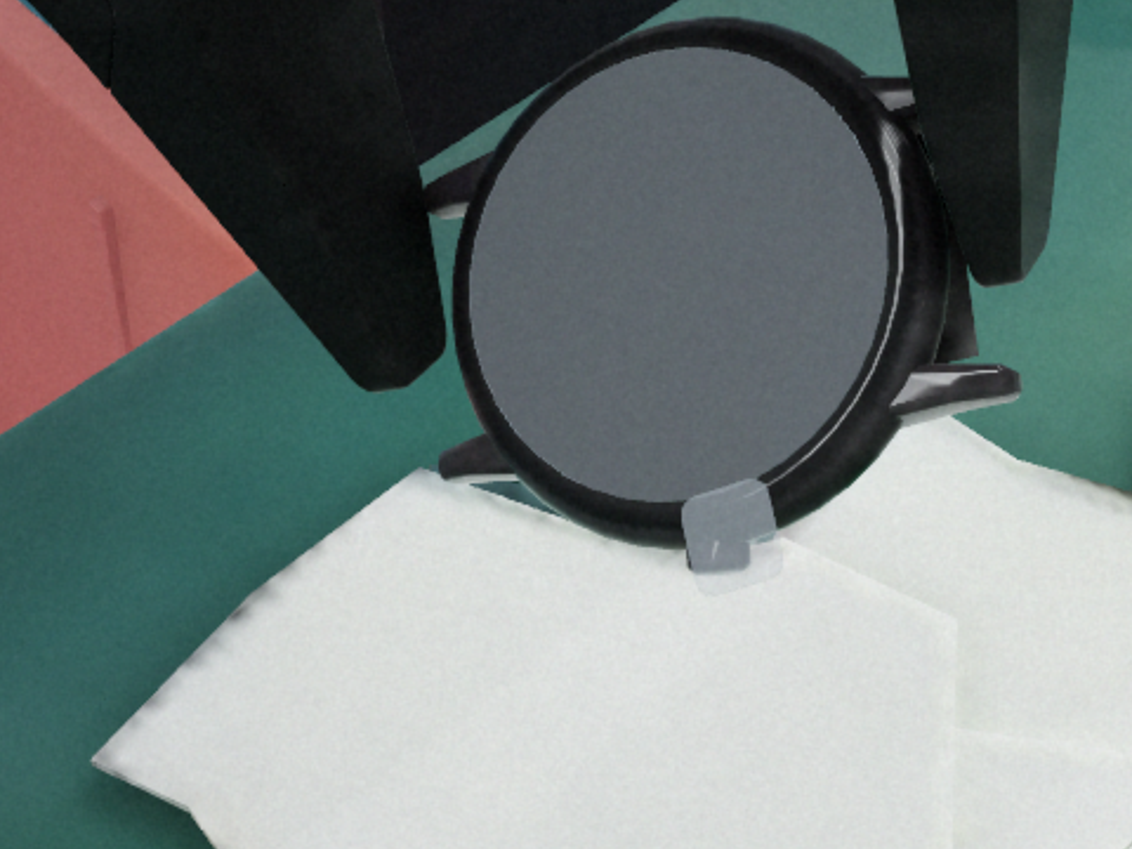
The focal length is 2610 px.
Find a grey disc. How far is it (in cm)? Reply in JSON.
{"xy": [720, 272], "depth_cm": 21.7}
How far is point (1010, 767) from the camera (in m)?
0.347
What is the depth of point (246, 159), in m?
0.218
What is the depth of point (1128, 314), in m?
0.406
